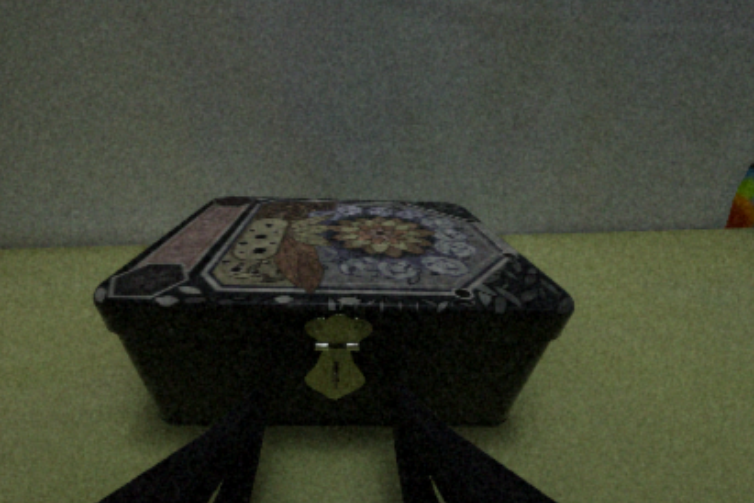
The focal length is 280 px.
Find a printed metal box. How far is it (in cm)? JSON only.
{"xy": [446, 289], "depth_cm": 10.3}
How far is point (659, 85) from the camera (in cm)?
29.2
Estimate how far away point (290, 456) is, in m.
0.118
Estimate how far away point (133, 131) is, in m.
0.239
